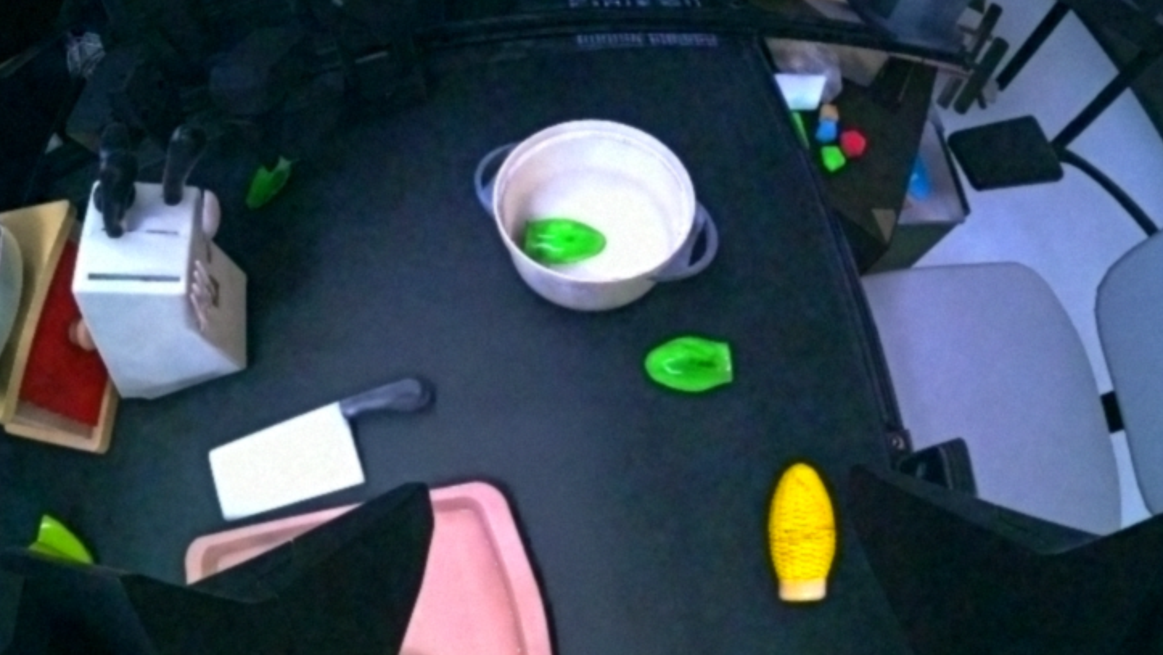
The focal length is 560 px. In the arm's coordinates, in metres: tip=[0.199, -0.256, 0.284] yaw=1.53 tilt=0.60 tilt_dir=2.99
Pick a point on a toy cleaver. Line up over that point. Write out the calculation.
Toy cleaver: at (308, 441)
Spot straight below the gripper: (592, 531)
Gap right in the image: about -0.171 m
Gap up in the image: about 0.052 m
Image right, in the arm's axes = (cos(yaw), sin(yaw)) = (cos(1.53), sin(1.53)) = (0.041, 0.999)
Image up, in the arm's axes = (-sin(yaw), cos(yaw)) = (-0.999, 0.041)
Move = gap right * image right + gap up * image up = -0.171 * (0.041, 0.999) + 0.052 * (-0.999, 0.041) = (-0.059, -0.169) m
Goal = tip + move = (0.199, -0.256) + (-0.059, -0.169) = (0.140, -0.425) m
Length of the move = sqrt((-0.059)^2 + (-0.169)^2) = 0.179 m
Lined up before moving (within 0.02 m)? 0.179 >= 0.02, so no
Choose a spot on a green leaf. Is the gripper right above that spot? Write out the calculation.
Green leaf: at (695, 358)
Spot straight below the gripper: (592, 531)
Gap right in the image: about 0.065 m
Gap up in the image: about 0.099 m
Image right, in the arm's axes = (cos(yaw), sin(yaw)) = (cos(1.53), sin(1.53)) = (0.041, 0.999)
Image up, in the arm's axes = (-sin(yaw), cos(yaw)) = (-0.999, 0.041)
Move = gap right * image right + gap up * image up = 0.065 * (0.041, 0.999) + 0.099 * (-0.999, 0.041) = (-0.096, 0.069) m
Goal = tip + move = (0.199, -0.256) + (-0.096, 0.069) = (0.103, -0.187) m
Length of the move = sqrt((-0.096)^2 + 0.069^2) = 0.118 m
Lined up (within 0.02 m)? 0.118 >= 0.02, so no
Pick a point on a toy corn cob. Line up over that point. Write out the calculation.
Toy corn cob: at (801, 568)
Spot straight below the gripper: (592, 531)
Gap right in the image: about 0.111 m
Gap up in the image: about -0.028 m
Image right, in the arm's axes = (cos(yaw), sin(yaw)) = (cos(1.53), sin(1.53)) = (0.041, 0.999)
Image up, in the arm's axes = (-sin(yaw), cos(yaw)) = (-0.999, 0.041)
Move = gap right * image right + gap up * image up = 0.111 * (0.041, 0.999) + (-0.028) * (-0.999, 0.041) = (0.033, 0.110) m
Goal = tip + move = (0.199, -0.256) + (0.033, 0.110) = (0.232, -0.146) m
Length of the move = sqrt(0.033^2 + 0.110^2) = 0.115 m
Lined up before moving (within 0.02 m)? 0.115 >= 0.02, so no
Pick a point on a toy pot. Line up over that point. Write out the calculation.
Toy pot: at (653, 184)
Spot straight below the gripper: (592, 531)
Gap right in the image: about 0.044 m
Gap up in the image: about 0.213 m
Image right, in the arm's axes = (cos(yaw), sin(yaw)) = (cos(1.53), sin(1.53)) = (0.041, 0.999)
Image up, in the arm's axes = (-sin(yaw), cos(yaw)) = (-0.999, 0.041)
Move = gap right * image right + gap up * image up = 0.044 * (0.041, 0.999) + 0.213 * (-0.999, 0.041) = (-0.211, 0.053) m
Goal = tip + move = (0.199, -0.256) + (-0.211, 0.053) = (-0.012, -0.203) m
Length of the move = sqrt((-0.211)^2 + 0.053^2) = 0.218 m
Lined up before moving (within 0.02 m)? 0.218 >= 0.02, so no
